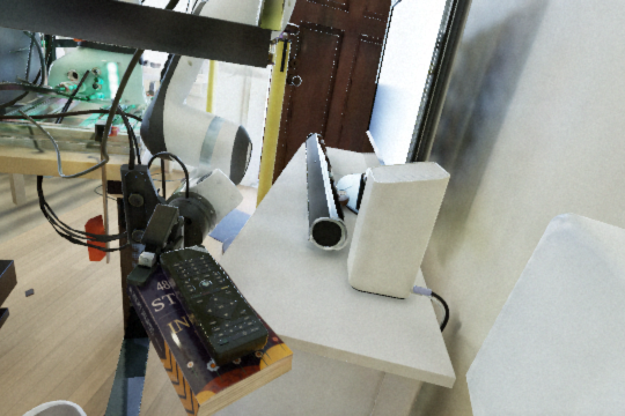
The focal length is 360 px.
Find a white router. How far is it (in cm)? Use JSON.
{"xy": [402, 209], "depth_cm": 53.0}
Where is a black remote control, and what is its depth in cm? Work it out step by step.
Position in the image: (219, 326)
Opposite edges: (187, 314), (235, 287)
Size in pixels = √((235 − 187)² + (314 − 287)²) = 55 px
Actual size ≈ 5.6 cm
Depth = focal length × actual size ÷ size in pixels = 360 × 5.6 ÷ 55 = 36.7 cm
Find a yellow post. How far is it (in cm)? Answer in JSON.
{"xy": [264, 185], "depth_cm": 169.7}
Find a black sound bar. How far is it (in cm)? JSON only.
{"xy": [321, 199], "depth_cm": 75.9}
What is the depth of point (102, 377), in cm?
109.4
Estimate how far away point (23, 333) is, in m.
1.200
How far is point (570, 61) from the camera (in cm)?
41.6
